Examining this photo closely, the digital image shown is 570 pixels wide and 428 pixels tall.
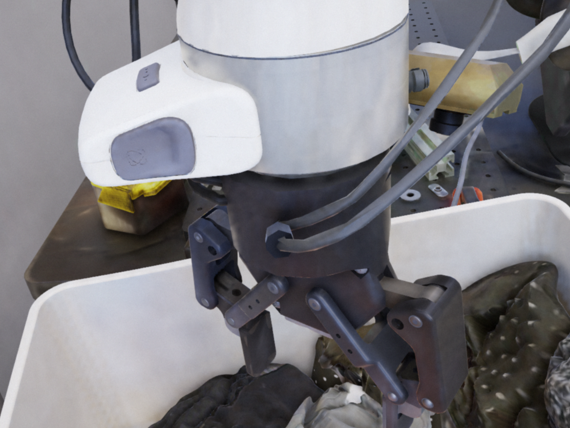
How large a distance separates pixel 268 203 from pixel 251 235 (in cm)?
2.3

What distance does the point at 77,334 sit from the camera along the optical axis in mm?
498

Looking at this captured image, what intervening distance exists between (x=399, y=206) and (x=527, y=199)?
0.148 meters

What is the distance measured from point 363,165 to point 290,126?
0.047 m

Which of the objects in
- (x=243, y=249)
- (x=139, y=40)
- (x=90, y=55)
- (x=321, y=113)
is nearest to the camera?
(x=321, y=113)

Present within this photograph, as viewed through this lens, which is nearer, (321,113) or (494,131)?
(321,113)

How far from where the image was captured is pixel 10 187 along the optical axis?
1.276m

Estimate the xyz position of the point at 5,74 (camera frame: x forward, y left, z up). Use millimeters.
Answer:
(1264, 526, 263)

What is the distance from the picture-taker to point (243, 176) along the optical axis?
272 mm

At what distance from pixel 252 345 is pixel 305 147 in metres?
0.175

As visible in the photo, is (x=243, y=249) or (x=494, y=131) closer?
(x=243, y=249)

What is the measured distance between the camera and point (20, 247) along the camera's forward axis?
1307 mm

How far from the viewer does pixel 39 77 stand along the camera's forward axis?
1.387m

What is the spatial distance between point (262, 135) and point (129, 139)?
0.156 feet

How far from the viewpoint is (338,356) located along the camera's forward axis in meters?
0.522

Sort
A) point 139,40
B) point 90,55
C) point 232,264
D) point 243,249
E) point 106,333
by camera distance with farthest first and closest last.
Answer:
point 90,55 → point 106,333 → point 232,264 → point 139,40 → point 243,249

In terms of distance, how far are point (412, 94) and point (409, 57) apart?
1.9cm

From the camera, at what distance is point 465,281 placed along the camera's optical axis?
20.71 inches

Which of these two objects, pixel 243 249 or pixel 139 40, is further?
pixel 139 40

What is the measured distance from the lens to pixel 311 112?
0.761 feet

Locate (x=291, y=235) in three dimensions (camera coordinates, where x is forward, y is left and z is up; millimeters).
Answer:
(242, -2, -8)

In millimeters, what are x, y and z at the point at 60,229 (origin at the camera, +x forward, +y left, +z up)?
(678, 226, -16)

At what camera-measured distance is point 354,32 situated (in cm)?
22.2
